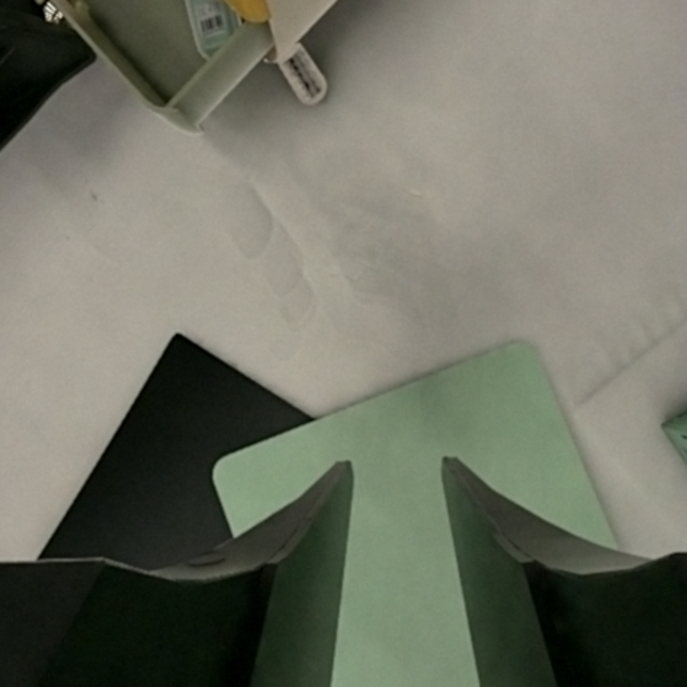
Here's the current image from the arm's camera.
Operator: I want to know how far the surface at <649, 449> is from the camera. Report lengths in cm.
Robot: 21cm
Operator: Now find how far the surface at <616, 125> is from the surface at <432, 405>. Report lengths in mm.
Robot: 201mm
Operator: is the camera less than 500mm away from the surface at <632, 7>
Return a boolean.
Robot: true
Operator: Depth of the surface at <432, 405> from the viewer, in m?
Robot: 0.23m
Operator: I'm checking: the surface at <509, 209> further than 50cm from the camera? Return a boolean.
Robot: false
